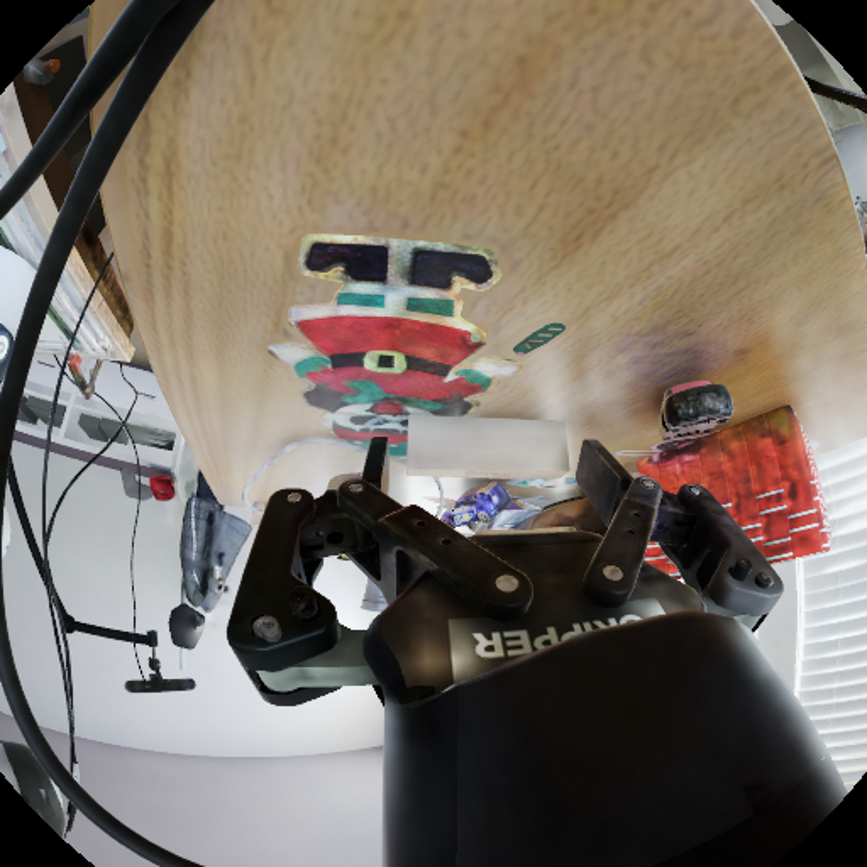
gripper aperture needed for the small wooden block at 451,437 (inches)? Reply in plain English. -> The small wooden block at 451,437 measures 1.1 inches across.
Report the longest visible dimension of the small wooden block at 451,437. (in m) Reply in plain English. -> The physical length of the small wooden block at 451,437 comes to roughly 0.075 meters.
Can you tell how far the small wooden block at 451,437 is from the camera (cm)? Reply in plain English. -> The camera sees the small wooden block at 451,437 at a depth of 17.1 centimeters.
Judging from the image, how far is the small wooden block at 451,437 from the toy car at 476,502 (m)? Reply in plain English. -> The actual distance between the small wooden block at 451,437 and the toy car at 476,502 is close to 0.121 meters.
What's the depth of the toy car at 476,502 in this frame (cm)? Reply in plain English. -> From the viewpoint of this photo, the toy car at 476,502 is 27.9 centimeters away.
